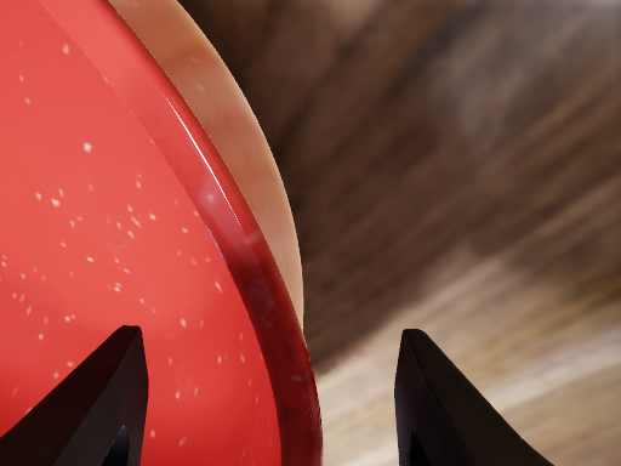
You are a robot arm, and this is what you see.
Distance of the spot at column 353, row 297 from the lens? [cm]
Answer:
14.7
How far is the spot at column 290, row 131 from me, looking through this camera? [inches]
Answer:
5.2
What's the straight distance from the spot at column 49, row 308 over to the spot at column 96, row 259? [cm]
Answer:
2.7
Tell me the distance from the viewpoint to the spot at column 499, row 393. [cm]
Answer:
14.6
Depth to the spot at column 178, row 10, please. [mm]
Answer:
97
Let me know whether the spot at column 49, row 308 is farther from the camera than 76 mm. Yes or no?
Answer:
Yes.
